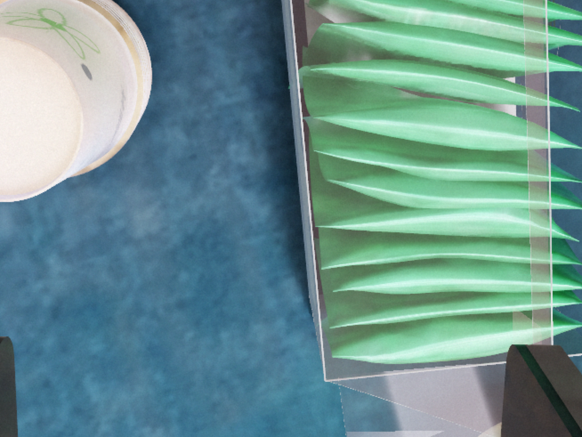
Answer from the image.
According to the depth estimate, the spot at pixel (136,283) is 0.446 m from the camera.
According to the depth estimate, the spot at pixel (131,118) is 0.389 m from the camera.
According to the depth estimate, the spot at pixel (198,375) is 0.459 m from the camera.
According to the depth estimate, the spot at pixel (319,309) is 0.355 m from the camera.
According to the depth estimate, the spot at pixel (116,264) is 0.443 m from the camera.
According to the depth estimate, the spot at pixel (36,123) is 0.313 m from the camera.
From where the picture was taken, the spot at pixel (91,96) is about 0.320 m away.
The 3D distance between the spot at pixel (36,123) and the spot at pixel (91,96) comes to 0.020 m.
